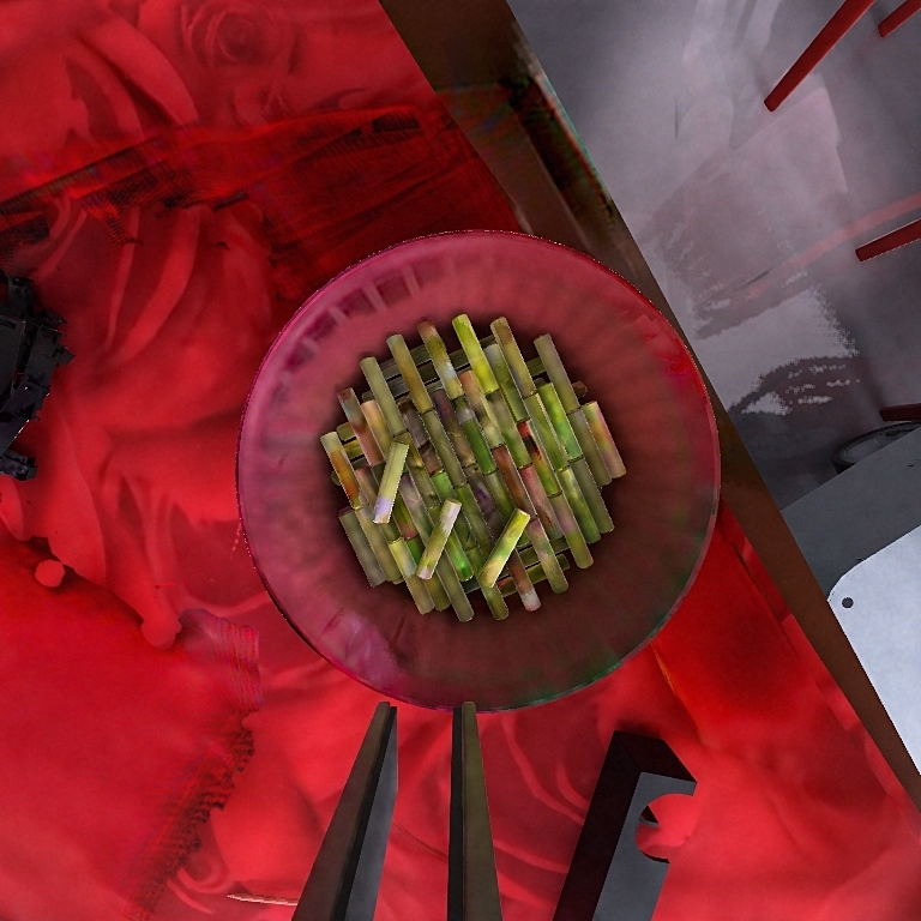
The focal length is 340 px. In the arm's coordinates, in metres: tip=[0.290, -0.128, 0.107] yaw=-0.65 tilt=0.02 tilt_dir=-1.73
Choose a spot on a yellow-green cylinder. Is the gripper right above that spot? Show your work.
Yellow-green cylinder: at (383, 505)
Where the gripper would land: (437, 637)
Gap right in the picture ≈ -0.022 m
Gap up in the picture ≈ 0.074 m
Picture right, in the arm's axes = (cos(yaw), sin(yaw)) = (cos(-0.65), sin(-0.65)) = (0.796, -0.605)
Picture up, in the arm's axes = (-sin(yaw), cos(yaw)) = (0.605, 0.796)
Move = gap right * picture right + gap up * picture up = -0.022 * (0.796, -0.605) + 0.074 * (0.605, 0.796) = (0.027, 0.072) m
New position = tip + move = (0.290, -0.128) + (0.027, 0.072) = (0.317, -0.056) m
Length of the move = sqrt(0.027^2 + 0.072^2) = 0.077 m
Lined up (within 0.02 m)? 0.077 >= 0.02, so no
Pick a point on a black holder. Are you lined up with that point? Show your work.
Black holder: at (634, 768)
Where the gripper would land: (437, 637)
Gap right in the picture ≈ 0.093 m
Gap up in the picture ≈ -0.051 m
Picture right, in the arm's axes = (cos(yaw), sin(yaw)) = (cos(-0.65), sin(-0.65)) = (0.796, -0.605)
Picture up, in the arm's axes = (-sin(yaw), cos(yaw)) = (0.605, 0.796)
Move = gap right * picture right + gap up * picture up = 0.093 * (0.796, -0.605) + (-0.051) * (0.605, 0.796) = (0.043, -0.097) m
New position = tip + move = (0.290, -0.128) + (0.043, -0.097) = (0.333, -0.225) m
Length of the move = sqrt(0.043^2 + (-0.097)^2) = 0.106 m
Lined up (within 0.02 m)? 0.106 >= 0.02, so no
